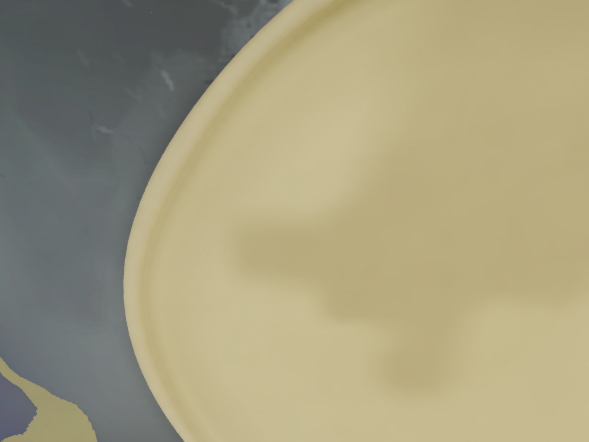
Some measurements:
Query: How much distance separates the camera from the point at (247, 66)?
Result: I'd say 8.1 inches.
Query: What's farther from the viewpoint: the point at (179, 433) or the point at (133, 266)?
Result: The point at (179, 433) is deeper.
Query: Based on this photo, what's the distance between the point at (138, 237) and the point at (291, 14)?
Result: 4.8 inches or so.
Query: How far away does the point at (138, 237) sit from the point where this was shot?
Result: Somewhere near 9.6 inches.
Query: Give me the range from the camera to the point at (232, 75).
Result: Depth: 8.2 inches.
